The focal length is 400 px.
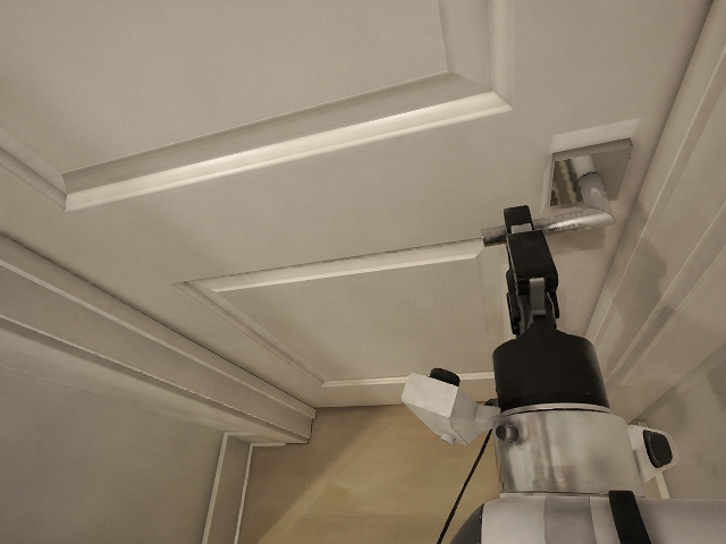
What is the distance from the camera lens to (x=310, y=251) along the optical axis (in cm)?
52.5

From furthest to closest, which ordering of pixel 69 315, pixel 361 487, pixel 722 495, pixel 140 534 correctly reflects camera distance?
pixel 361 487 → pixel 140 534 → pixel 722 495 → pixel 69 315

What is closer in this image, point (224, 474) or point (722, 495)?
point (722, 495)

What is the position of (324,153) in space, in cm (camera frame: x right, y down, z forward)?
(-3.6, -11.3, 38.1)

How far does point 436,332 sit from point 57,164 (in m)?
0.61

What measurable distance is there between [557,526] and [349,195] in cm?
33.7

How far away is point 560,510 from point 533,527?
0.052 feet

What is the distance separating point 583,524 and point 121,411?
1.01m

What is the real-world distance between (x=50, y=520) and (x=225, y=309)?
51.5 centimetres

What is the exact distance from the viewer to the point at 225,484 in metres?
1.19

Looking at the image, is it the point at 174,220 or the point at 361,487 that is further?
the point at 361,487

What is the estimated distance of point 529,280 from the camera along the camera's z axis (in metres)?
0.28

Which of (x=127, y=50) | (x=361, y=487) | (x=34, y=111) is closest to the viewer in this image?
(x=127, y=50)

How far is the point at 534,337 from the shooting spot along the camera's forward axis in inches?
11.36

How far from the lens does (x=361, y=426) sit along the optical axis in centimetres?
125.3

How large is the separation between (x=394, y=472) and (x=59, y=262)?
3.230 feet

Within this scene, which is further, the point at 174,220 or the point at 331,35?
the point at 174,220

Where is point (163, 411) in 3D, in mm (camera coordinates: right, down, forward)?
(-501, 352, 1007)

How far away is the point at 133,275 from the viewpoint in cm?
59.9

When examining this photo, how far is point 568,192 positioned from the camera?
0.40 meters

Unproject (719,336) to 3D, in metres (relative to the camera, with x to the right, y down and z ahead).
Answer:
(0.411, 0.074, 0.461)

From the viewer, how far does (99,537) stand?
2.701 ft

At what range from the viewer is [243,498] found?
124.4 centimetres
